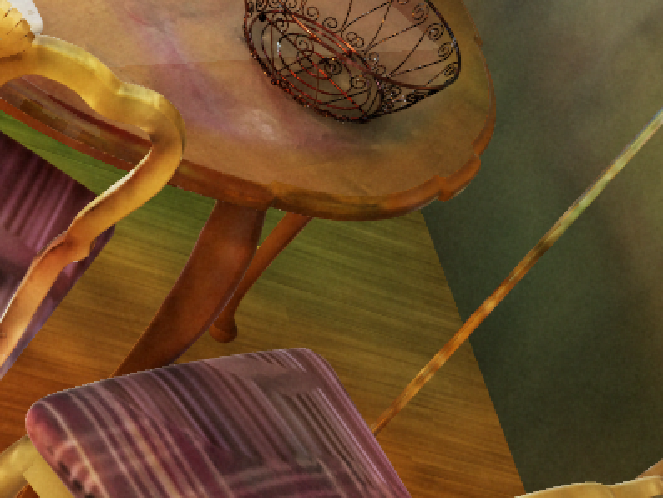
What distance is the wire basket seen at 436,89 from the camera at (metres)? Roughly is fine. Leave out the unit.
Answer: 2.1
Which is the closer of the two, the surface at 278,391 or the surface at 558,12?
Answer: surface at 278,391
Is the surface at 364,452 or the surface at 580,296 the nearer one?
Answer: surface at 364,452
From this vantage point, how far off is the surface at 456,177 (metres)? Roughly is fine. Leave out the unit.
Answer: 2.3
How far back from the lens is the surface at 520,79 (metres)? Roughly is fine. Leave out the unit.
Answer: 3.6
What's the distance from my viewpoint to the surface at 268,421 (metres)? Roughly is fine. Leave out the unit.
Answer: 2.2
